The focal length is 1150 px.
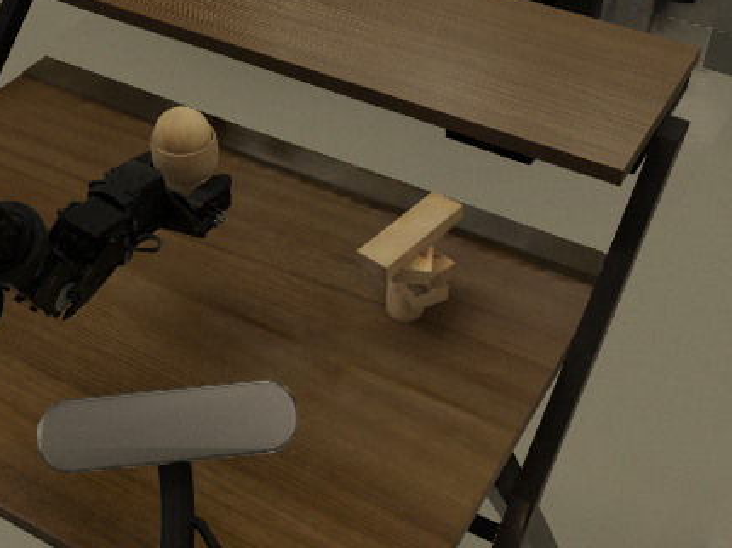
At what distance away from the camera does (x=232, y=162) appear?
107.2 centimetres

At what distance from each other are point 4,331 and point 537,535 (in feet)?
1.828

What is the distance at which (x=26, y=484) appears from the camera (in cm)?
79.8

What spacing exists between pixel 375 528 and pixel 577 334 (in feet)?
0.790

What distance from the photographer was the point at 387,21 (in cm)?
101.1

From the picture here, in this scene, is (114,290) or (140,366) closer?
(140,366)

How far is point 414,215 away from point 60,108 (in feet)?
1.433

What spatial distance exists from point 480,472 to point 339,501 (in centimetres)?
10.3

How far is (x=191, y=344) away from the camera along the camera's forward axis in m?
0.900

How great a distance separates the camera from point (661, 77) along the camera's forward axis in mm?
955

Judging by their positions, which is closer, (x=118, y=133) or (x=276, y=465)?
(x=276, y=465)

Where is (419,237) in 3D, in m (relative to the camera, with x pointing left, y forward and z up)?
(-0.040, 0.867, 0.028)

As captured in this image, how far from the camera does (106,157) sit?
1072mm

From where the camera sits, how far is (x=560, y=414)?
2.977ft

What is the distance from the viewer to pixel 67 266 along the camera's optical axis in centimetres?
71.8

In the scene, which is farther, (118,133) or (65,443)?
(118,133)

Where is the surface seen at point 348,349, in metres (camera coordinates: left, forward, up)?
(0.014, 0.902, -0.059)
